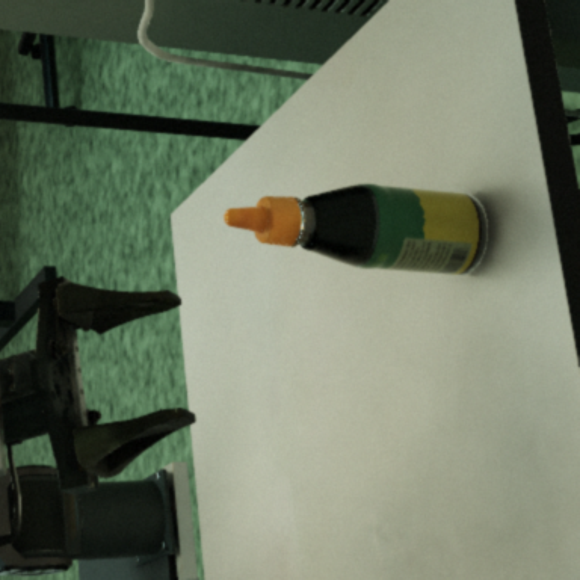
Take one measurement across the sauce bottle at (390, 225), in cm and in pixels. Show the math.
Actual size ≈ 5.4 cm
Endpoints: (387, 270), (393, 187)
Apparent size = √((393 − 387)² + (270 − 187)²) = 83 px
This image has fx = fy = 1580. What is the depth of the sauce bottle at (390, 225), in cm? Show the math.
Distance = focal length × actual size / apparent size = 1580 × 5.4 / 83 = 102.8 cm
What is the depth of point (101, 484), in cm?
148.2
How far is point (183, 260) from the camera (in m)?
1.530
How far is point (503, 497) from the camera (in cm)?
101.7
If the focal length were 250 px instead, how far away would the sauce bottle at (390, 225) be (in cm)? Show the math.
Distance = focal length × actual size / apparent size = 250 × 5.4 / 83 = 16.3 cm
